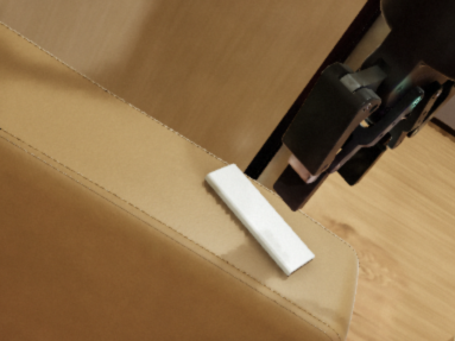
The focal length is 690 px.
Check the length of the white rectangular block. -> ~3.6 in
